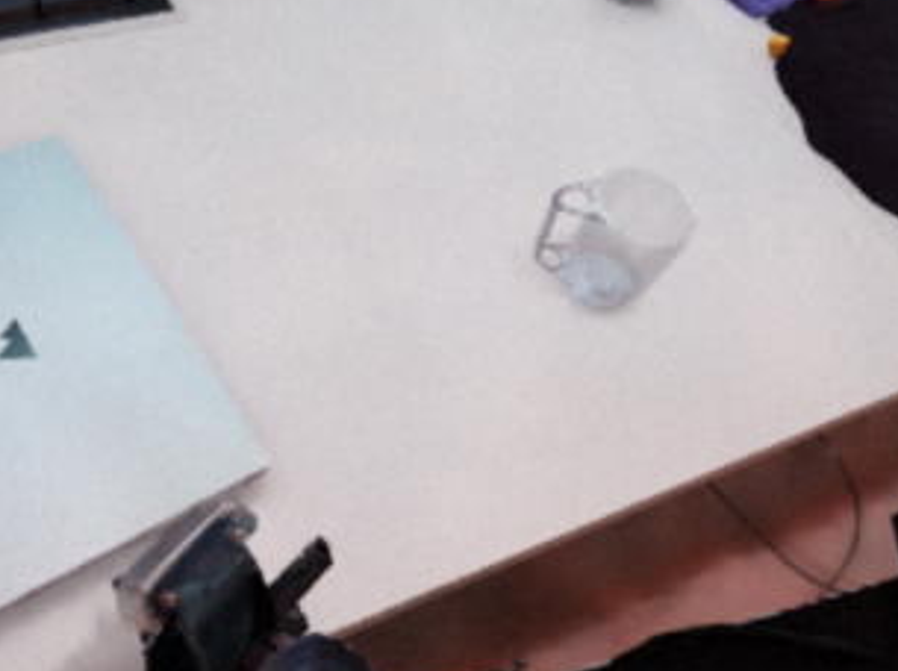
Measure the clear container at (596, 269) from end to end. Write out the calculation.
Physical span: about 11.2 cm
Edges: (562, 281), (664, 178)
Span in the image = sqrt((664 - 562)^2 + (281 - 178)^2) = 145 px
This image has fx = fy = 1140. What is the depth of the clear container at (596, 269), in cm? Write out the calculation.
Depth = focal length * physical span / span in the image = 1140 * 11.2 / 145 = 88.1 cm
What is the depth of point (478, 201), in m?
0.963
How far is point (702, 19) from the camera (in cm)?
117.3
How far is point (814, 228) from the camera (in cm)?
101.6
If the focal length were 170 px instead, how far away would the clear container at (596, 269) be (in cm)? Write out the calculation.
Depth = focal length * physical span / span in the image = 170 * 11.2 / 145 = 13.1 cm
